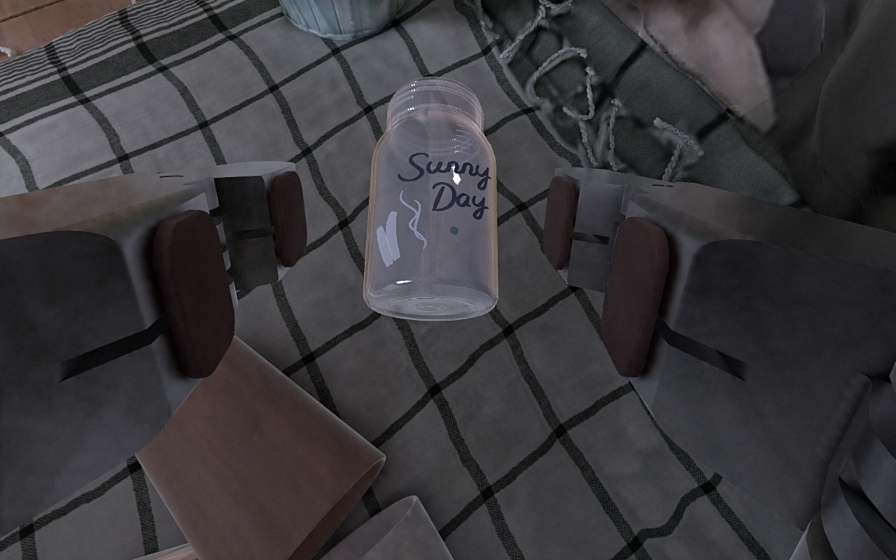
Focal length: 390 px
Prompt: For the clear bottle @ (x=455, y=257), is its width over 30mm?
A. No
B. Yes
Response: B. Yes

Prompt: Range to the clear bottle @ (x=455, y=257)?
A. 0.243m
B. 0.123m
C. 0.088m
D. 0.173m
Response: D. 0.173m

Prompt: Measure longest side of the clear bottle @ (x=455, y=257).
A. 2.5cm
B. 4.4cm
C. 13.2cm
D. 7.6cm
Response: C. 13.2cm

